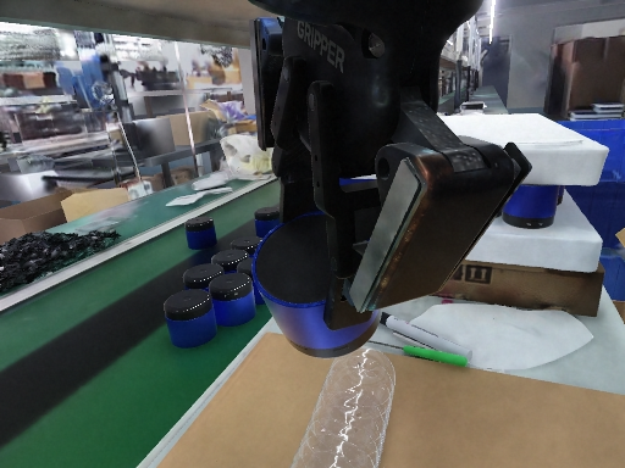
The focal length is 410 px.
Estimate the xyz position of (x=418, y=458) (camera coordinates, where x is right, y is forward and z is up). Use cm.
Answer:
(8.1, 31.6, -17.4)

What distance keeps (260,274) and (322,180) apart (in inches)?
2.97

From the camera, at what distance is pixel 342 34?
0.116 meters

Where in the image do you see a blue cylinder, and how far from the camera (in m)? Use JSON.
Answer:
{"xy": [538, 215], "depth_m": 0.482}

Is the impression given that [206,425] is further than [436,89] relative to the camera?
Yes

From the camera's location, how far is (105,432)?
38.6cm

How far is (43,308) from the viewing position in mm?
632

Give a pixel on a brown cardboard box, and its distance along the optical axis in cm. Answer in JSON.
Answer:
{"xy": [525, 279], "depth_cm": 50.2}

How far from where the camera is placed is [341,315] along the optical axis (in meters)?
0.174

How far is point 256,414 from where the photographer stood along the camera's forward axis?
371 millimetres

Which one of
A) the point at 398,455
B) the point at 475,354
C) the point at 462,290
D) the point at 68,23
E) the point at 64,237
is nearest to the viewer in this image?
the point at 398,455

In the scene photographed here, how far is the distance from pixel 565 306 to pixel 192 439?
441 millimetres

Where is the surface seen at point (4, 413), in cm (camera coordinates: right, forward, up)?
(-31.5, 41.9, -18.4)

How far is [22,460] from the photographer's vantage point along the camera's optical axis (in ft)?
1.188

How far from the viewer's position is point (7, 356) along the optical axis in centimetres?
51.6

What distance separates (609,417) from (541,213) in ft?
0.743

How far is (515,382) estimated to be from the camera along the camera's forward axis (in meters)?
0.387

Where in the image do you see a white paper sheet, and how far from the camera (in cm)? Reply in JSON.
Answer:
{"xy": [525, 332], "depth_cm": 45.8}

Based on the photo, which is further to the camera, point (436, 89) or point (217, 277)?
point (217, 277)

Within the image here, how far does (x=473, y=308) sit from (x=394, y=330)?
4.18 inches
